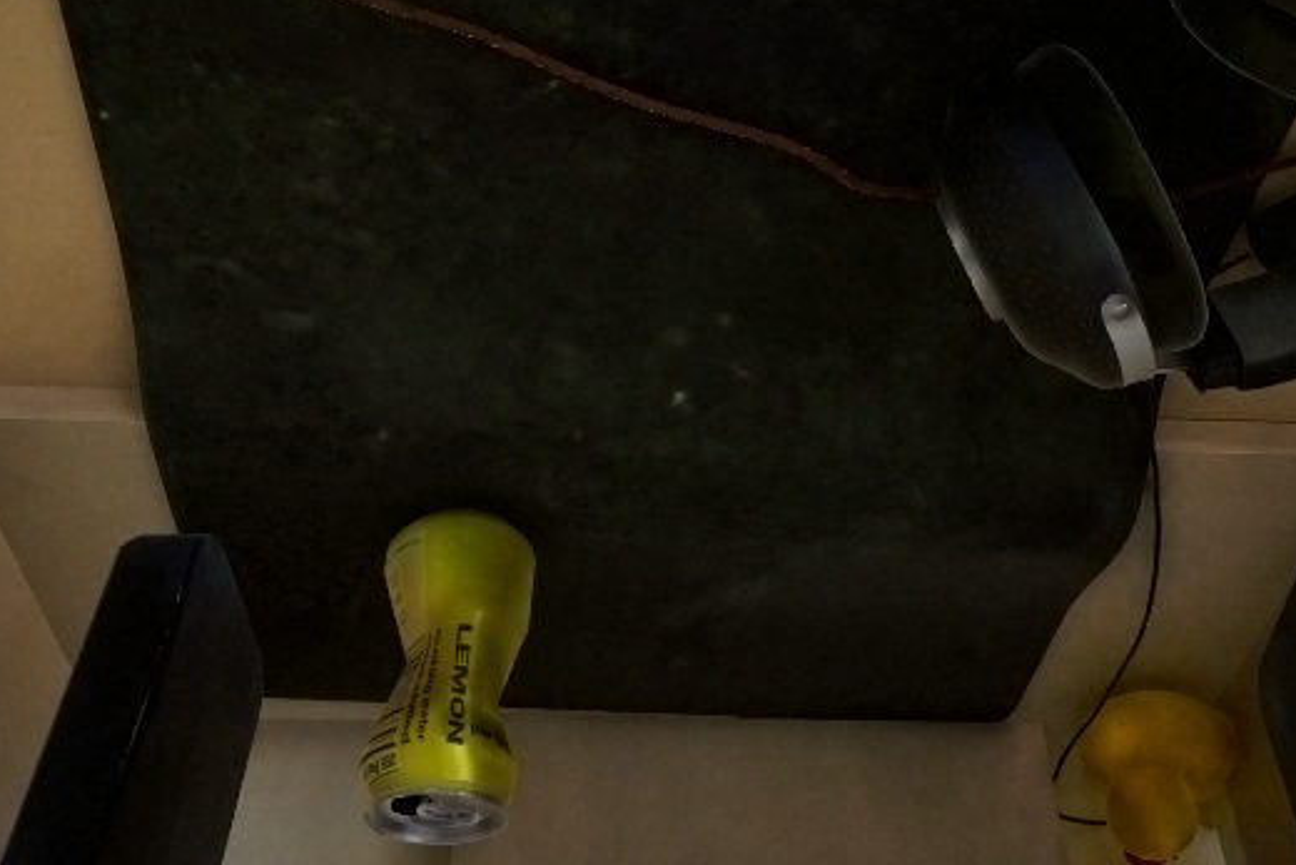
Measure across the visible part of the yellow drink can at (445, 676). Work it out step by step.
Actual size ≈ 11.2 cm
Edges: (436, 784), (461, 508)
Apparent size = √((461 - 436)² + (784 - 508)²) = 277 px
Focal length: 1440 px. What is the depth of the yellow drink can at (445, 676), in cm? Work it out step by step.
Depth = focal length · actual size / apparent size = 1440 · 11.2 / 277 = 58.2 cm
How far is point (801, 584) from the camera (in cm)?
65.4
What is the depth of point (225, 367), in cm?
55.4
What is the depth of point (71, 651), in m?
0.70
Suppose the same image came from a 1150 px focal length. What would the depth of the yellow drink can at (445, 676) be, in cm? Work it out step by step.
Depth = focal length · actual size / apparent size = 1150 · 11.2 / 277 = 46.5 cm
